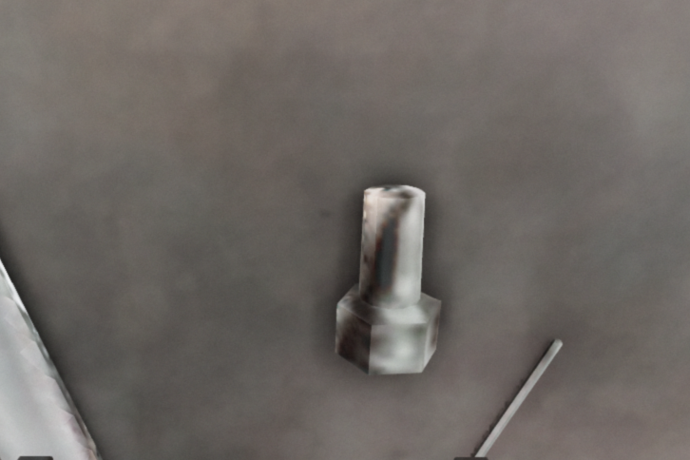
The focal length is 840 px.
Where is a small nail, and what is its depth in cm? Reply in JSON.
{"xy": [490, 435], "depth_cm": 15.3}
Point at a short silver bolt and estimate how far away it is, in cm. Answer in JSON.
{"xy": [390, 319], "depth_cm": 12.8}
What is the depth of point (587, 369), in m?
0.147
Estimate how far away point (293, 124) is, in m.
0.127
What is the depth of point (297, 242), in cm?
13.6
